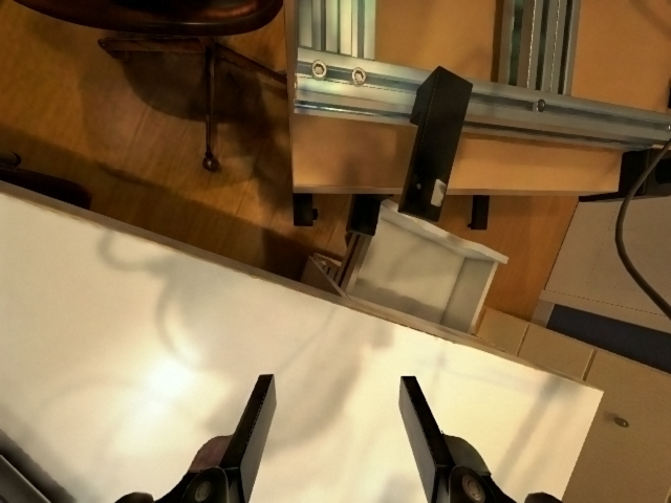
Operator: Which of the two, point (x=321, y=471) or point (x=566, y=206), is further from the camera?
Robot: point (x=566, y=206)
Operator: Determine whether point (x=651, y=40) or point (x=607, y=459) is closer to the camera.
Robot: point (x=651, y=40)
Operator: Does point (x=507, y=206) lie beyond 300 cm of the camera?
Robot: no
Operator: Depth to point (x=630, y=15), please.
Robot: approximately 22.5 cm
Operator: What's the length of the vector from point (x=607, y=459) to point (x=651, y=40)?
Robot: approximately 111.8 cm
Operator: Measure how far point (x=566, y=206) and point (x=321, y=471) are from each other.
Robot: approximately 195.5 cm
